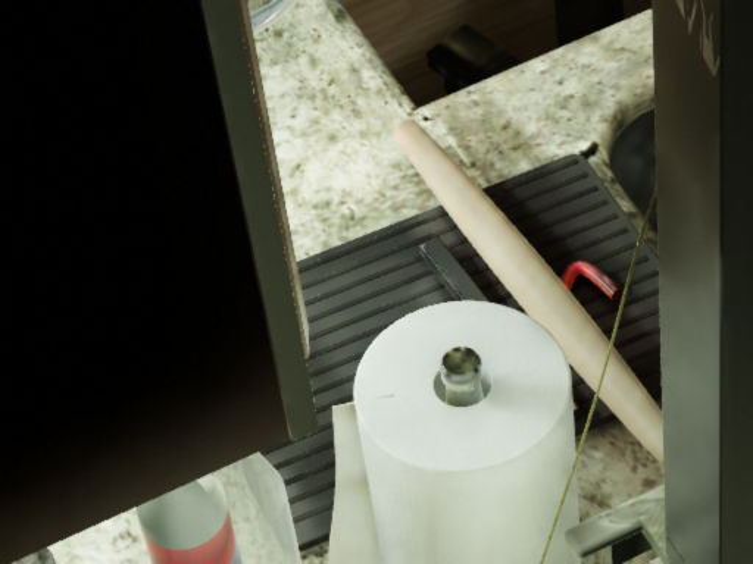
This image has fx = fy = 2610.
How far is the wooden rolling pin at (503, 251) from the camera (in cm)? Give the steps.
Actual span ≈ 4.0 cm
Edges: (488, 265), (523, 235)
Span in the image = √((523 - 488)² + (265 - 235)²) = 46 px
Distance = focal length · actual span / span in the image = 2610 · 4.0 / 46 = 227.0 cm
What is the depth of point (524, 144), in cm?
243.7
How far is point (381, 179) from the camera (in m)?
2.426
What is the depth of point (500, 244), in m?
2.292
